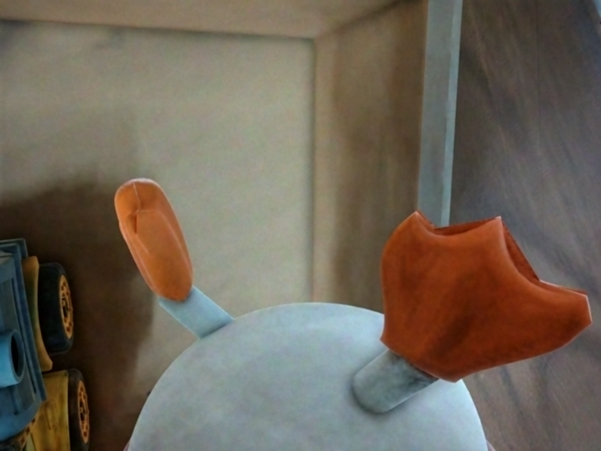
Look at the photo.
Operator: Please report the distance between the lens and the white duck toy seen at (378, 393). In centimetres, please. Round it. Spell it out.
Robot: Six centimetres.
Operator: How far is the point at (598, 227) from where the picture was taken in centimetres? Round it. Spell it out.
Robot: Twenty-eight centimetres.
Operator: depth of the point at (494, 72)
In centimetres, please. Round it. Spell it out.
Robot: Twenty-five centimetres.
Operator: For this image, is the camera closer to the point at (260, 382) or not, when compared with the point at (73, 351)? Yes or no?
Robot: Yes.
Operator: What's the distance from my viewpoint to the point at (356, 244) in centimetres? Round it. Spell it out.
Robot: Eighteen centimetres.
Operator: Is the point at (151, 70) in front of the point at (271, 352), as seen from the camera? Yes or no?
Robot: No.
